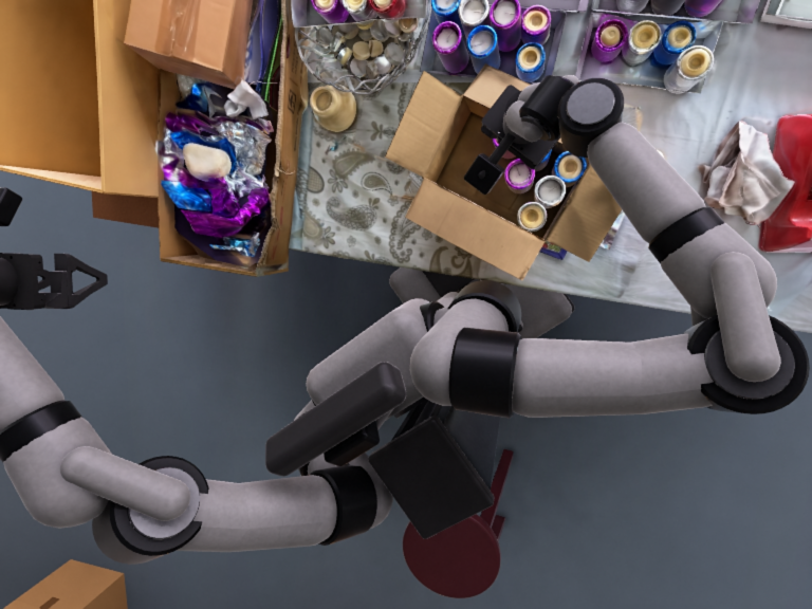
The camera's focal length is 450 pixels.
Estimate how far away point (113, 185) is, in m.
0.854
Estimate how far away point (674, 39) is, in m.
0.746
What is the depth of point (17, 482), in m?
0.379
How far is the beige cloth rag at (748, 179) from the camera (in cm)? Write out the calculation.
Real span ≈ 14.2 cm
Edge pixels: (716, 150), (778, 206)
Apparent span = √((778 - 716)² + (206 - 150)²) = 84 px
Depth = focal length · real span / apparent span = 450 · 14.2 / 84 = 76.1 cm
